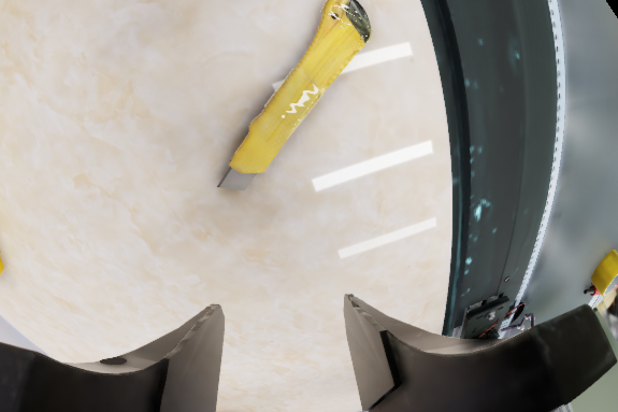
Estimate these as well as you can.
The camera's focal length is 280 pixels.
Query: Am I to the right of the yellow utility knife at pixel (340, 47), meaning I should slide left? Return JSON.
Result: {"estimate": false}
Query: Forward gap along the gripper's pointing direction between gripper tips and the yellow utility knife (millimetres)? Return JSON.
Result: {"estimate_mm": 89}
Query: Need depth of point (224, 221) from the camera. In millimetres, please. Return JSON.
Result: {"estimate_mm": 218}
